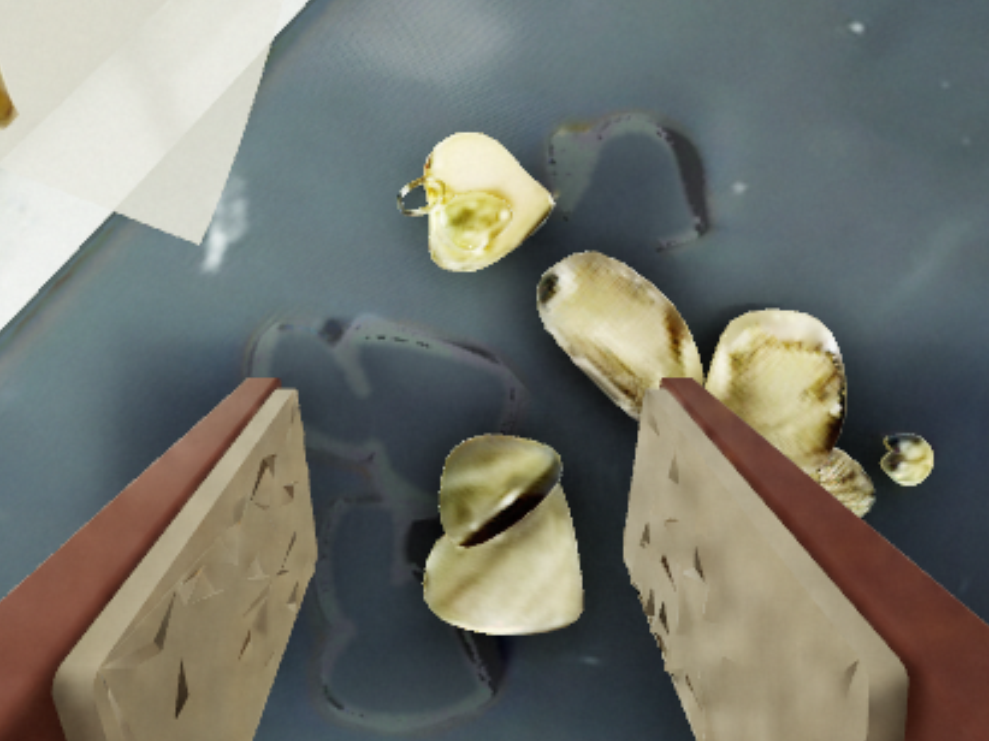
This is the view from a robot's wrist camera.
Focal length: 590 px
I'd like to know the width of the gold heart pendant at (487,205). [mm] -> 18 mm
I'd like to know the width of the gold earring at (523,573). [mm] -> 20 mm
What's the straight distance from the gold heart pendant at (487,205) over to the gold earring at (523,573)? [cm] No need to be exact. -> 6 cm
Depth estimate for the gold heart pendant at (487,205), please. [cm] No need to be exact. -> 9 cm
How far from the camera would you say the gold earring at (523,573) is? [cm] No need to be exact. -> 9 cm
